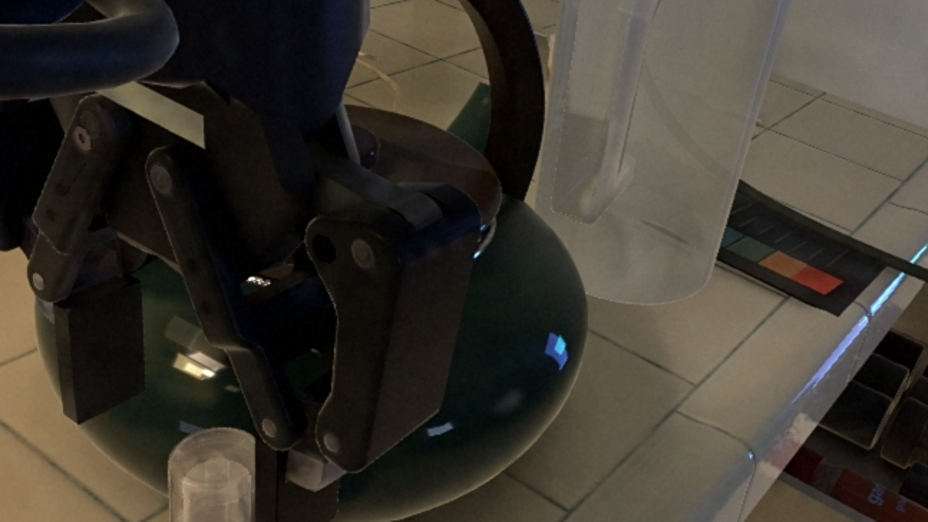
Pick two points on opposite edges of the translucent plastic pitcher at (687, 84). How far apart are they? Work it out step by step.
Actual size ≈ 10.7 cm
Edges: (550, 67), (764, 95)
Apparent size = √((764 − 550)² + (95 − 67)²) = 216 px
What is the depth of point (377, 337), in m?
0.19
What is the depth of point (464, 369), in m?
0.35
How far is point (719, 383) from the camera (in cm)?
49.5
